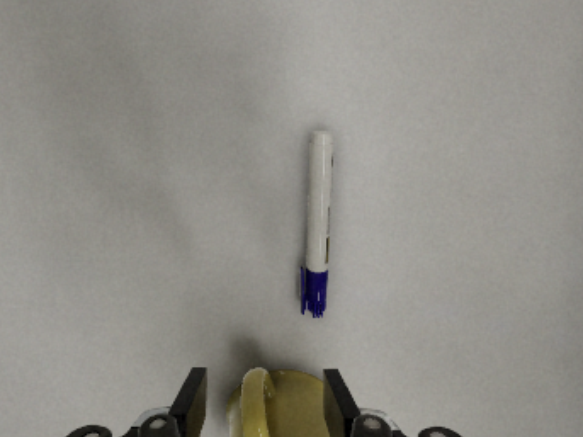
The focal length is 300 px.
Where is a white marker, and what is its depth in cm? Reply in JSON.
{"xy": [322, 209], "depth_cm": 18.8}
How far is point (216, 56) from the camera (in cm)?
17.4
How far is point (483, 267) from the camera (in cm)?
22.1
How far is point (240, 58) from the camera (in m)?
0.174
